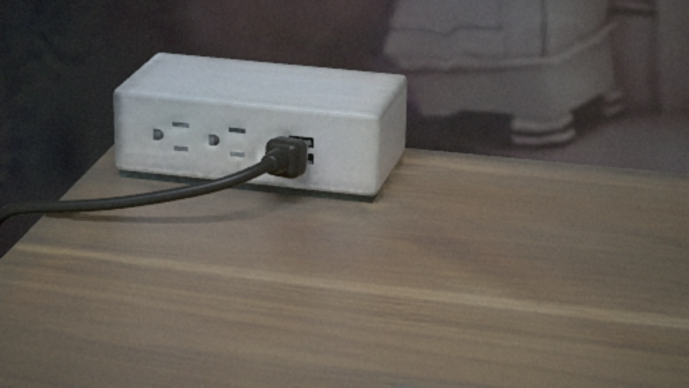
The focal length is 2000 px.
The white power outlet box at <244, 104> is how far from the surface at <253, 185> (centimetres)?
~4.4 centimetres.
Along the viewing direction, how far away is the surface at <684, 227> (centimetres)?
~99.0 centimetres.
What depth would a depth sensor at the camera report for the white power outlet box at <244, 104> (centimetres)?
~101.0 centimetres.
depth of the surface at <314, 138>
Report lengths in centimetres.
~100.6 centimetres.
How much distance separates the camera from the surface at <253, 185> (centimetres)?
~102.5 centimetres.
